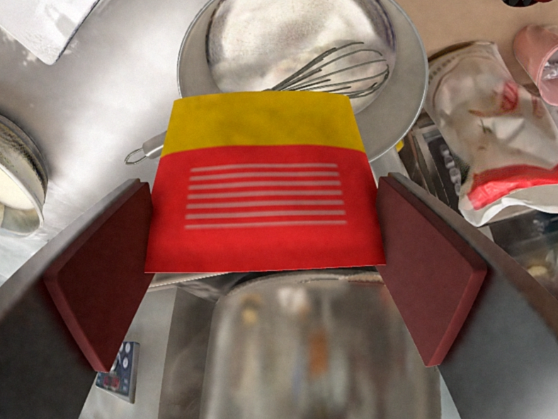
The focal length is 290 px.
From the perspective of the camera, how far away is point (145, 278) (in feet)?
0.210

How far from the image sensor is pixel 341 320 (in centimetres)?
21.7

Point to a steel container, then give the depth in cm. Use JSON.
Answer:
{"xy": [336, 345], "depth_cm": 20.5}

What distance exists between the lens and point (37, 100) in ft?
0.794

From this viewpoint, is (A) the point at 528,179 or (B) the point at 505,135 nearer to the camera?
(A) the point at 528,179

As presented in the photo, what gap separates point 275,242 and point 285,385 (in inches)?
7.00

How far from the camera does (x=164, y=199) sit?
73 millimetres

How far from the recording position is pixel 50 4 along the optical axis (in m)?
0.135

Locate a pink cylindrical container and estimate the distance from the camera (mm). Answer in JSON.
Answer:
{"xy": [531, 49], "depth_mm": 640}

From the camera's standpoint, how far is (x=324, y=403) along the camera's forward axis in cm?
17.8

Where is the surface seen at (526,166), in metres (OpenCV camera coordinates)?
(0.551, -0.108, 0.477)

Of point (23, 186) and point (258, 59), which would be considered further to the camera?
point (23, 186)

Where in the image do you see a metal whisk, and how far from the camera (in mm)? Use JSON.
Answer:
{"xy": [316, 61], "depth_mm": 190}

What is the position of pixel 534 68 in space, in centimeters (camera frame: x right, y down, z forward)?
(89.2, -51.0, 64.7)

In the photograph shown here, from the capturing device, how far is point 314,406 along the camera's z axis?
0.178 metres

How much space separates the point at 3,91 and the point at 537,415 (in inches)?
17.96

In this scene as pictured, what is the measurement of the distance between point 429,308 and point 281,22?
8.26 inches

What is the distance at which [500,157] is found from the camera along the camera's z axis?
1.776 ft

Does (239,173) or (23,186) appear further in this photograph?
(23,186)

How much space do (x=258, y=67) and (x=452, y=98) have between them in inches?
33.46
